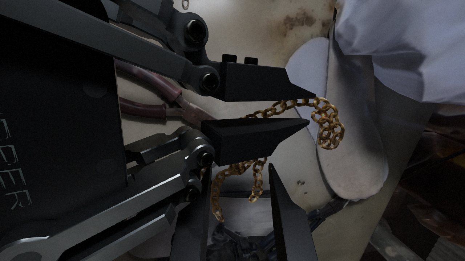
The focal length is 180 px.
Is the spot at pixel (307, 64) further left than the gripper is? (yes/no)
no
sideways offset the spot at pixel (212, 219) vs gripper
left: 3.1 cm
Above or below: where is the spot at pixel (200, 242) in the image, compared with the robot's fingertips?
below
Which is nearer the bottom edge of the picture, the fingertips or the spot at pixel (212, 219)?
the spot at pixel (212, 219)
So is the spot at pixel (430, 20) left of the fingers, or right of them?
right
